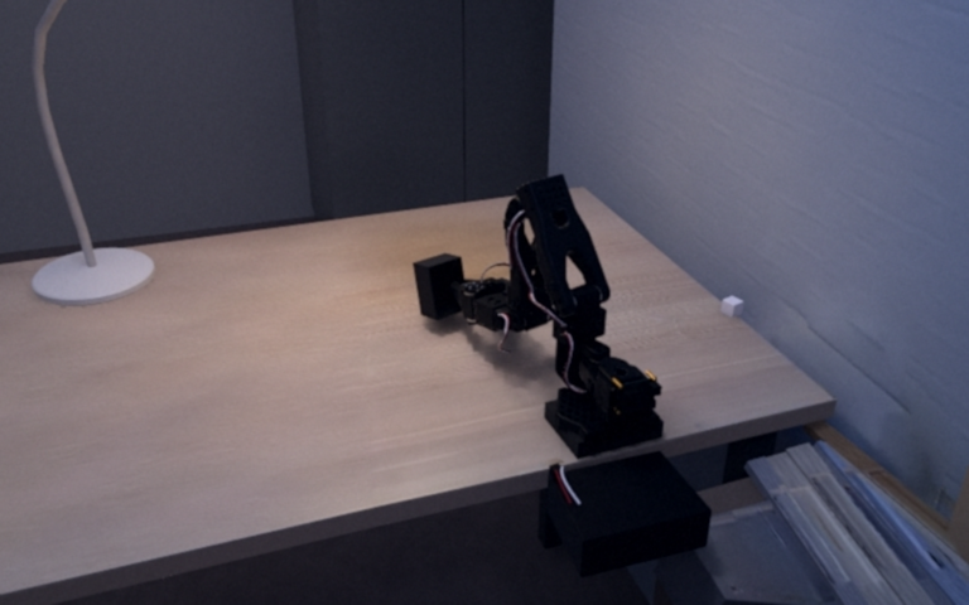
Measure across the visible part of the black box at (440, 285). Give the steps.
Real size ≈ 7.8 cm
Edges: (436, 255), (446, 317)
Size in the image = √((446 − 436)² + (317 − 255)²) = 63 px
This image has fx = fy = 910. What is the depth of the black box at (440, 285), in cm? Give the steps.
Distance from the camera = focal length × real size ÷ size in the image = 910 × 7.8 ÷ 63 = 112.7 cm
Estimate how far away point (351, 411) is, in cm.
99.8
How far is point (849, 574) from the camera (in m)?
0.906
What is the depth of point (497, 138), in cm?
303.9
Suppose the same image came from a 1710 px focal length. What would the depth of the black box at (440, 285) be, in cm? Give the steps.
Distance from the camera = focal length × real size ÷ size in the image = 1710 × 7.8 ÷ 63 = 211.7 cm
